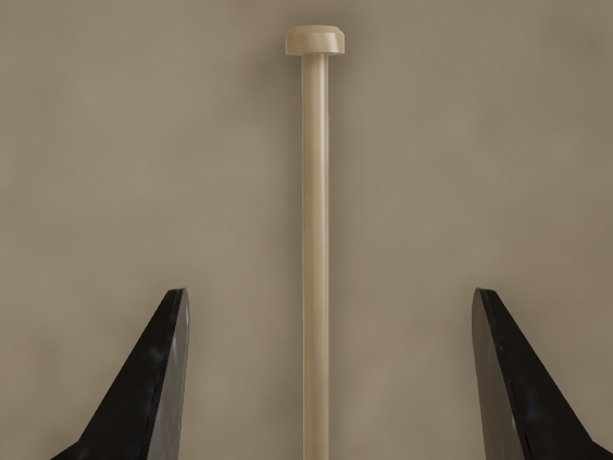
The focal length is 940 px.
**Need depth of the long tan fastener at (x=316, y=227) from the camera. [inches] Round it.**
5 inches.

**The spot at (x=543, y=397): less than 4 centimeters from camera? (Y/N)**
N.

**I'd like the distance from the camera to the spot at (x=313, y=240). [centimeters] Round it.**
13 centimeters.

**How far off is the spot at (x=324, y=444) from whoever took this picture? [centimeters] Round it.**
13 centimeters.

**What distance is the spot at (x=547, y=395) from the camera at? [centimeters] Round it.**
10 centimeters.

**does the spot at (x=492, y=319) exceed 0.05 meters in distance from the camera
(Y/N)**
Y.

